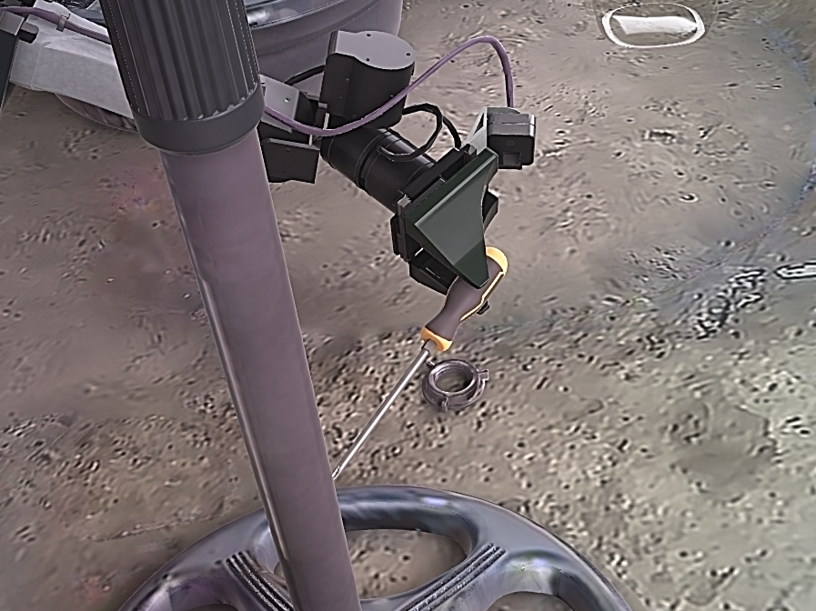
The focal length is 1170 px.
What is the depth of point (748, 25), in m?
1.421
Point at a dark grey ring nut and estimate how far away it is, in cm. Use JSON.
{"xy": [448, 403], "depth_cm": 100.0}
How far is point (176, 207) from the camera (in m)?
0.446
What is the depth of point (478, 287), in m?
0.916
